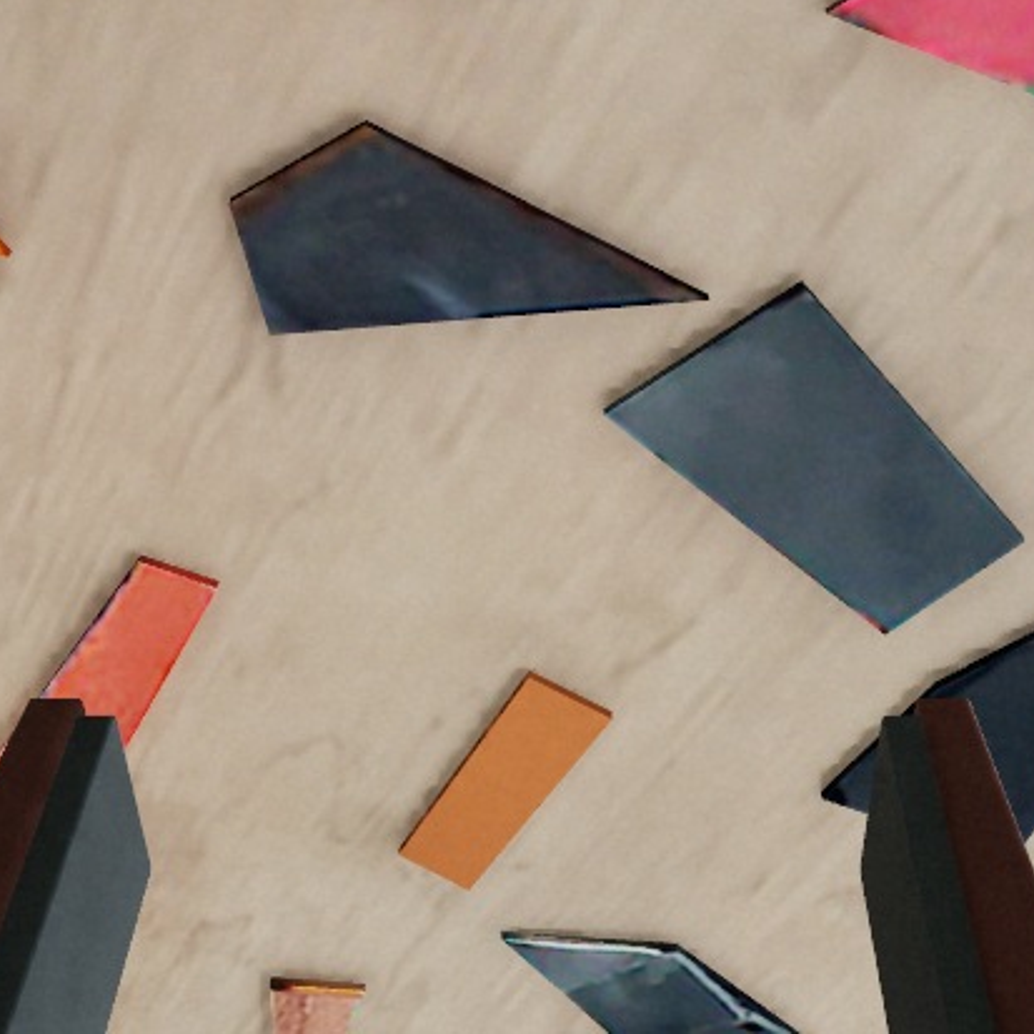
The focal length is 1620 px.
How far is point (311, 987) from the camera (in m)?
0.322
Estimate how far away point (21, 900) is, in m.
0.117
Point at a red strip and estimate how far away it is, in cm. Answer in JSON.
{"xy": [146, 634], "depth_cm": 26.8}
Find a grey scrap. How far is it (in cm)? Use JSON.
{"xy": [732, 429], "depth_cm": 24.4}
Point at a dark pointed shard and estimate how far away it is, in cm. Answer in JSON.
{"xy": [306, 234], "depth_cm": 22.5}
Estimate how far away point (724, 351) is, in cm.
23.6
